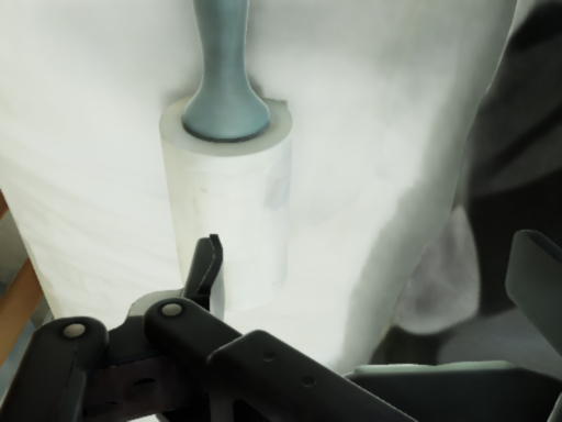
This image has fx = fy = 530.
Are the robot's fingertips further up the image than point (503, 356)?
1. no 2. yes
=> 2. yes
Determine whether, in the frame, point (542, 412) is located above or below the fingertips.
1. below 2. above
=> 1. below
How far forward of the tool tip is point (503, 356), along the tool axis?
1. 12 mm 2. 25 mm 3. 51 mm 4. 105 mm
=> 3. 51 mm
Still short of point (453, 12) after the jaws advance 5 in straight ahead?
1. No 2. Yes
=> 1. No
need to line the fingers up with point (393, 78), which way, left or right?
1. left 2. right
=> 2. right
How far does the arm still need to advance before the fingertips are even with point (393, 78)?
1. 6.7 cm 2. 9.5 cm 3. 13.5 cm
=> 2. 9.5 cm
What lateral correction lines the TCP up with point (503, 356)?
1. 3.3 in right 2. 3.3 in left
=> 1. 3.3 in right
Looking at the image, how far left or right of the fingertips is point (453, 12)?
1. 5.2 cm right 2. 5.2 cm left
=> 1. 5.2 cm right
